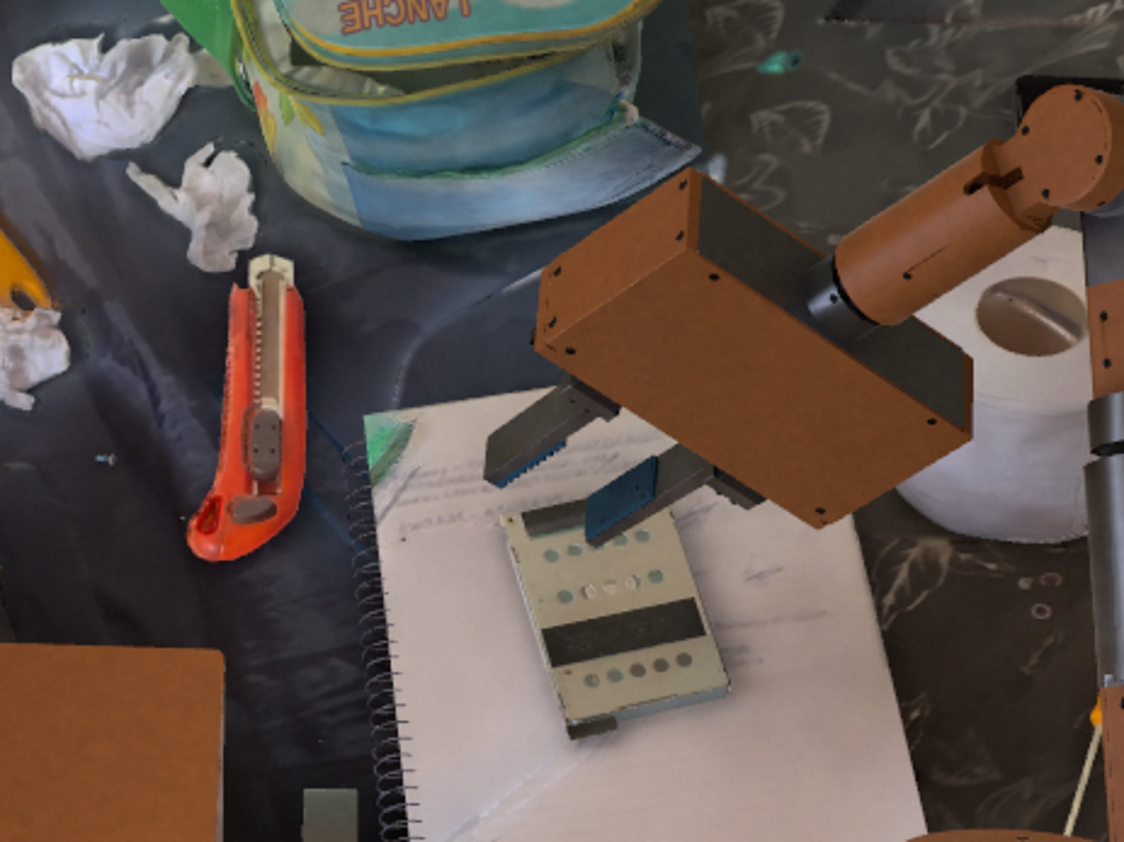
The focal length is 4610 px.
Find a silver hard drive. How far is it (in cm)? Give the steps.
Location: (659, 656)
Edge pixels: (534, 631), (694, 580)
Span in pixels = sqrt((694 - 534)^2 + (631 - 580)^2) = 168 px
True span ≈ 7.4 cm
Depth = focal length * true span / span in pixels = 4610 * 7.4 / 168 = 203.1 cm
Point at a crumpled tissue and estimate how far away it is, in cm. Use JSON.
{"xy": [122, 90], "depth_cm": 218.6}
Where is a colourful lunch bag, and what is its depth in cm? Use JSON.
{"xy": [377, 180], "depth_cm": 211.6}
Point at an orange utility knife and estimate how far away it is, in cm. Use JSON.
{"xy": [275, 377], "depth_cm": 209.5}
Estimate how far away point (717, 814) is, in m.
1.949
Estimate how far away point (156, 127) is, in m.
2.188
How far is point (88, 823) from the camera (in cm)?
124.7
